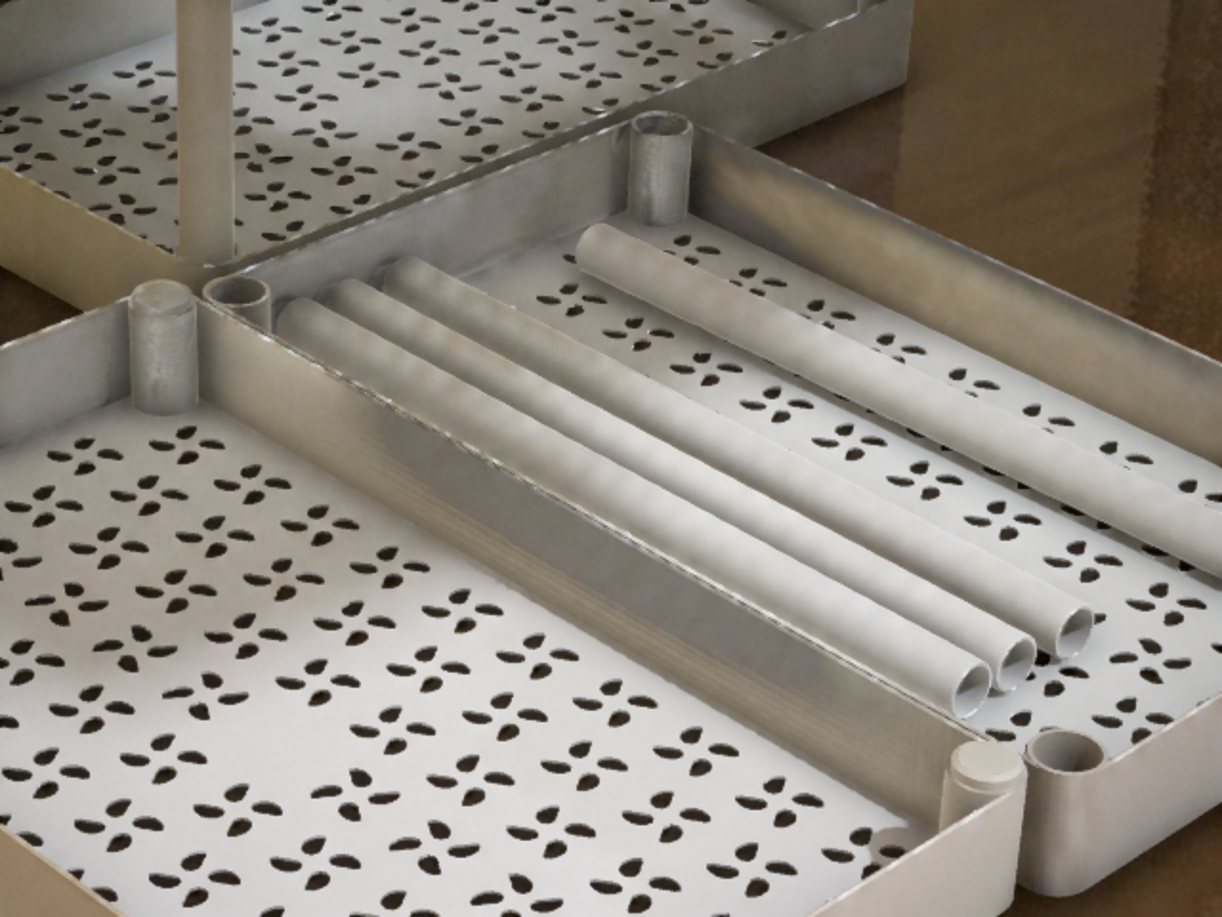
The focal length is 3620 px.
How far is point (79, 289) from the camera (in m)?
1.087
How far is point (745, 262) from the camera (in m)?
1.127
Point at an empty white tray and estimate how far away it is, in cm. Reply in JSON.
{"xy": [121, 390], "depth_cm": 103.5}
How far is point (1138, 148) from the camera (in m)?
1.222
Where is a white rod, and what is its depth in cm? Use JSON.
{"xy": [1200, 535], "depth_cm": 97.3}
